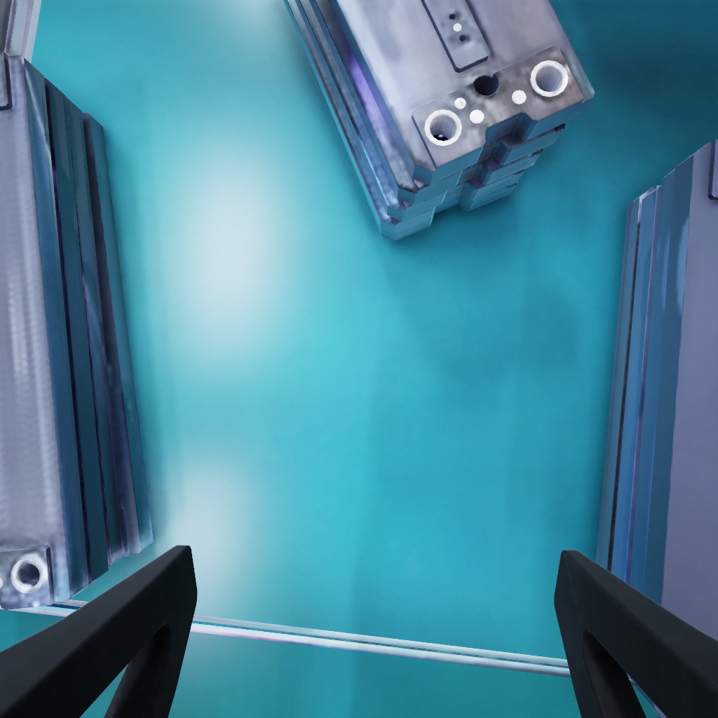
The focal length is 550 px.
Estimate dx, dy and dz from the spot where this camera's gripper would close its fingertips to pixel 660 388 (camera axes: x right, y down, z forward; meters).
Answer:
(0.089, -0.035, 0.056)

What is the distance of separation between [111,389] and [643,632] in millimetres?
185

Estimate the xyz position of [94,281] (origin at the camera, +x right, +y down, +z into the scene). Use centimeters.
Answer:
(-9.7, -2.8, 20.1)

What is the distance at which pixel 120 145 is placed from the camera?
0.221 m

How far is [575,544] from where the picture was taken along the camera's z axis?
20.7 centimetres

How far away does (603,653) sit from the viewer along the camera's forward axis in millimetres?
97

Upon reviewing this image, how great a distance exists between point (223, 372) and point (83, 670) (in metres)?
0.148

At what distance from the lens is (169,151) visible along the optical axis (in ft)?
0.721

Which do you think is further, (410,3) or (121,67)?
(121,67)

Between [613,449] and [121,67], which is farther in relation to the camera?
[121,67]

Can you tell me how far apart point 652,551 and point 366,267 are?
136 mm

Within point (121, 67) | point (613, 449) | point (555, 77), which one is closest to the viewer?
point (555, 77)

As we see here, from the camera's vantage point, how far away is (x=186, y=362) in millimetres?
216

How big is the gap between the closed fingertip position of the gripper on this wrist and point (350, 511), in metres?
0.100

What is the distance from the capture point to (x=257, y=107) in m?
0.219

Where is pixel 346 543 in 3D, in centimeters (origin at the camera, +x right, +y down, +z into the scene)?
(-0.5, 7.0, 21.0)

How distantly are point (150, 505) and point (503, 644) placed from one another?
0.473 feet

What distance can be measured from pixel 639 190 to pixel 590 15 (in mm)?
72

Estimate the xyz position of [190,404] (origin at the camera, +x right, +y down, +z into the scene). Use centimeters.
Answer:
(-6.6, 1.8, 21.5)

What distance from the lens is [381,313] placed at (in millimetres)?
214

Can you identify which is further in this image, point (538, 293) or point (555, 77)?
point (538, 293)

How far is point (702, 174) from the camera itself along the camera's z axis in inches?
6.35

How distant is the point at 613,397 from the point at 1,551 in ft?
0.686

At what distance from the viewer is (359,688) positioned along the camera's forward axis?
20.8 centimetres

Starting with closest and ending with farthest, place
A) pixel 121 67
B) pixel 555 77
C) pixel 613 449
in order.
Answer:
pixel 555 77, pixel 613 449, pixel 121 67

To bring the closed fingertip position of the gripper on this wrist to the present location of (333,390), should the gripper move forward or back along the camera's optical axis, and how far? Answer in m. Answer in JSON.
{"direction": "forward", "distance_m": 0.100}

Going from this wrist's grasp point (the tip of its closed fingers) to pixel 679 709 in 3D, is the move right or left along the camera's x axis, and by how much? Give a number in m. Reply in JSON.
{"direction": "right", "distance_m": 0.037}
